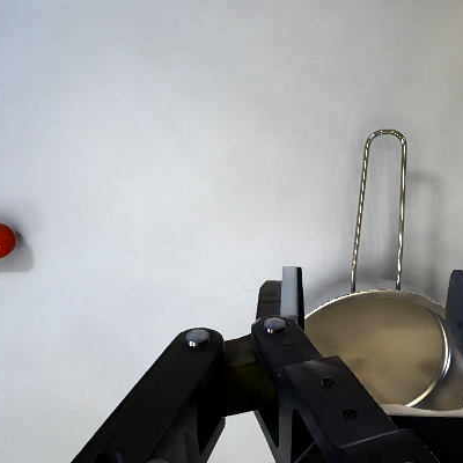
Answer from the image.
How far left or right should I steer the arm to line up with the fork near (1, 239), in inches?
left 6.4
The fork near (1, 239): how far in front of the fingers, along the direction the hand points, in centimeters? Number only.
5.7
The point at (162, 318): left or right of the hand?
left
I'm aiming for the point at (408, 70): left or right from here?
right
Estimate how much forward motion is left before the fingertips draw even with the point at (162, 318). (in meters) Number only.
0.067
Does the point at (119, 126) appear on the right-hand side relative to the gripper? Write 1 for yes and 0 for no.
0
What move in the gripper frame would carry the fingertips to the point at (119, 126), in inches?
left 4.2, then up 1.9, then forward 2.7
